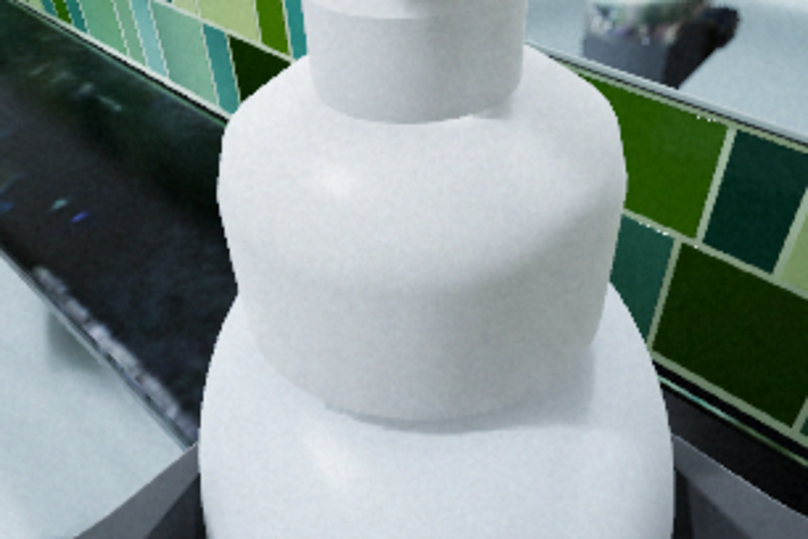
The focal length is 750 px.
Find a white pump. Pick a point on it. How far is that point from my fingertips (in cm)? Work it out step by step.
Where the fingertips would meet: pixel (427, 449), depth ≈ 11.7 cm
White pump: pixel (429, 183), depth ≈ 6.1 cm
Ahead = object depth − fingertip depth = 6.1 − 11.7 = -5.6 cm
Right of the fingertips ≈ -0.4 cm
Down from the fingertips ≈ -3.2 cm
Straight-line distance = √(ahead² + right² + down²) = √((-5.6)² + (-0.4)² + (-3.2)²) = 6.5 cm
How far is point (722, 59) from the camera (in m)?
0.174
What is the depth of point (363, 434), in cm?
7.6
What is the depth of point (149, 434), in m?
0.310
